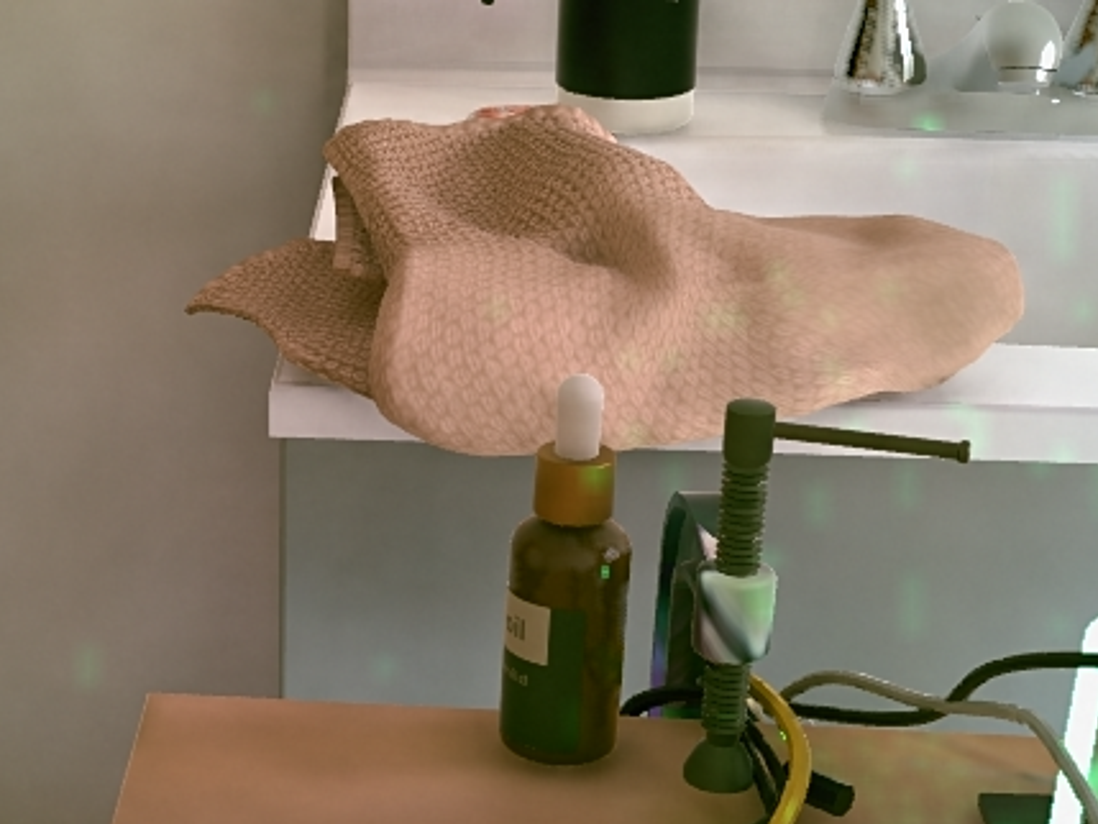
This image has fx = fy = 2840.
* **the small dropper bottle near 554,594 est. width (centimetres):** 3
* **closest between the small dropper bottle near 554,594 and the faucet handle near 881,62:** small dropper bottle
* **the small dropper bottle near 554,594 span (centimetres):** 12
* **camera depth of the pinkish-beige towel near 528,249 (centimetres):** 98
